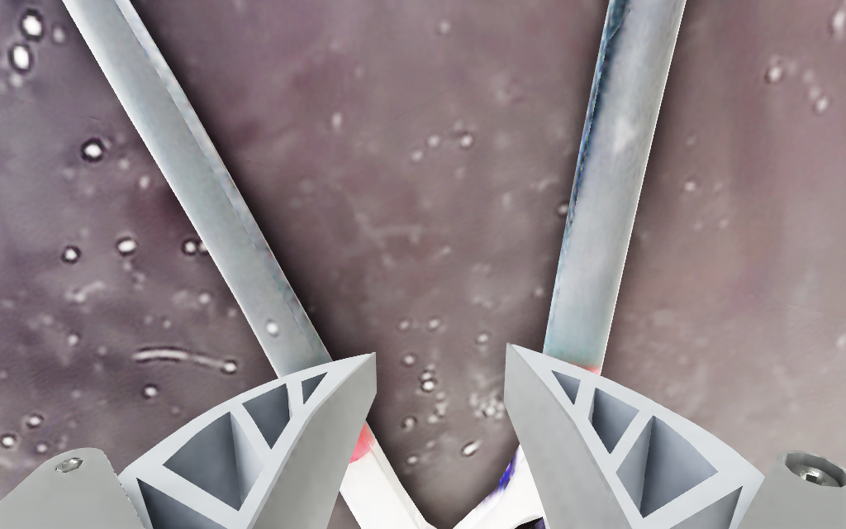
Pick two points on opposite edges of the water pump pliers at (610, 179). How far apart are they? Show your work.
True size ≈ 1.4 cm
Edge pixels: (575, 172), (641, 187)
Size in the image = √((641 - 575)² + (187 - 172)²) = 68 px
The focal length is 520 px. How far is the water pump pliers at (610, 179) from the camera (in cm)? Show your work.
Depth = focal length · true size / size in the image = 520 · 1.4 / 68 = 10.7 cm
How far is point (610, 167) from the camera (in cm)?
10.3
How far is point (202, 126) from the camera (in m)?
0.110
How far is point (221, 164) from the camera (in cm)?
11.0
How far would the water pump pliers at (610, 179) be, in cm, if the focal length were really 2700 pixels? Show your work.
Depth = focal length · true size / size in the image = 2700 · 1.4 / 68 = 55.6 cm
